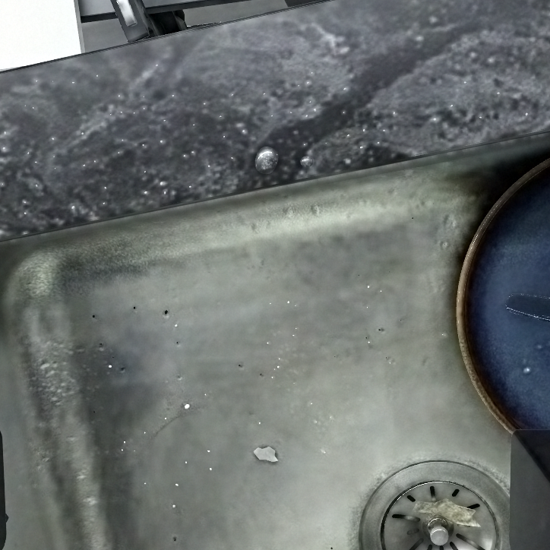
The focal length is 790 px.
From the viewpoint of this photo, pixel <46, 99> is 0.411 m away.
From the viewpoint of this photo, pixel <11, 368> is 0.555 m away.
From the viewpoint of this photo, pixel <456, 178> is 0.519 m away.
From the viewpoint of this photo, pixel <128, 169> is 0.410 m away.
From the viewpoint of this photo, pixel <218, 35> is 0.396 m away.
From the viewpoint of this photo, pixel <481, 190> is 0.523 m away.
